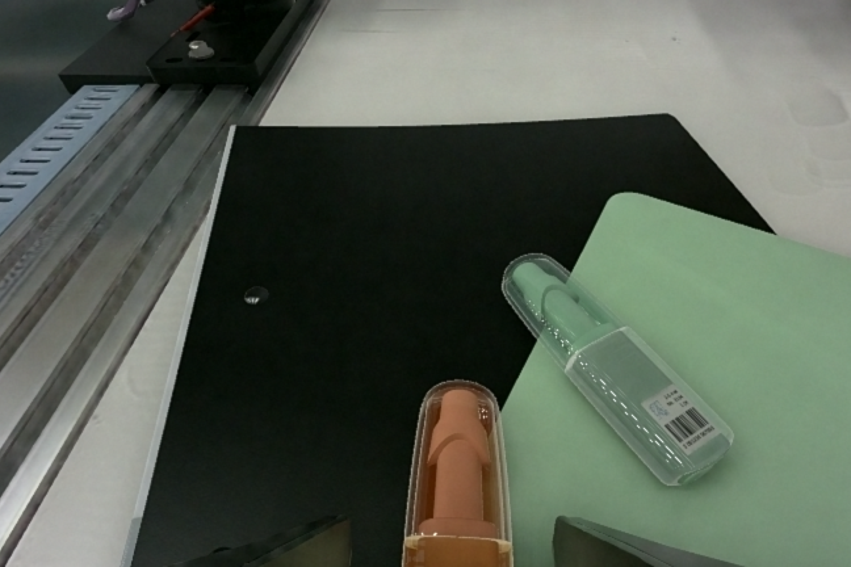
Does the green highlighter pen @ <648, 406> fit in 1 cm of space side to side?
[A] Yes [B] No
[B]
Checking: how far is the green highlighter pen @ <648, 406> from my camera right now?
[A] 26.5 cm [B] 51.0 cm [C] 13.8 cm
[C]
